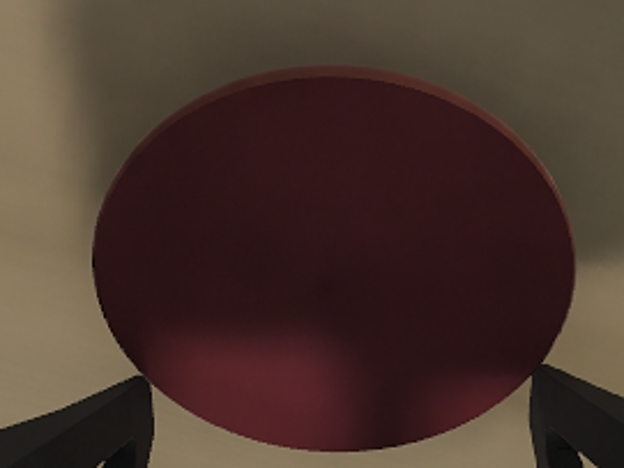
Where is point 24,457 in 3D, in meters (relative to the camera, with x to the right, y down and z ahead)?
(-0.039, 0.030, 0.119)

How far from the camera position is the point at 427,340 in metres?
0.166

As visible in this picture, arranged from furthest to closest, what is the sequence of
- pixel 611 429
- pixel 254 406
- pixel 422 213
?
pixel 254 406 > pixel 422 213 > pixel 611 429

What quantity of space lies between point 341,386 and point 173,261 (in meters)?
0.045

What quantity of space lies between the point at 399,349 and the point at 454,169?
4.3 cm

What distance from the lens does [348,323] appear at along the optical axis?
0.540 ft

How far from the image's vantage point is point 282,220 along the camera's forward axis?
5.92 inches

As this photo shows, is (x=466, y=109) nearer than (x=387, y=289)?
Yes

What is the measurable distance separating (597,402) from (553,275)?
0.028 metres

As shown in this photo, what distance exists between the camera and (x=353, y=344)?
168mm

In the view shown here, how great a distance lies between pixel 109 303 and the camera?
163 millimetres

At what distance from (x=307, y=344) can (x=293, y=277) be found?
17mm

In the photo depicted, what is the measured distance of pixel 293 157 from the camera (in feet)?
0.468

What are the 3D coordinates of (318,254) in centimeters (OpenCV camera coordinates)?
(0.1, 0.4, 15.5)

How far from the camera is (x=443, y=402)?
0.580 feet

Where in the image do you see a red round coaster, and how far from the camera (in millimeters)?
(367, 238), 152 millimeters

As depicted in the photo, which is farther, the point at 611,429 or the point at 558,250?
the point at 558,250

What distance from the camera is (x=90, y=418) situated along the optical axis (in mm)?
143
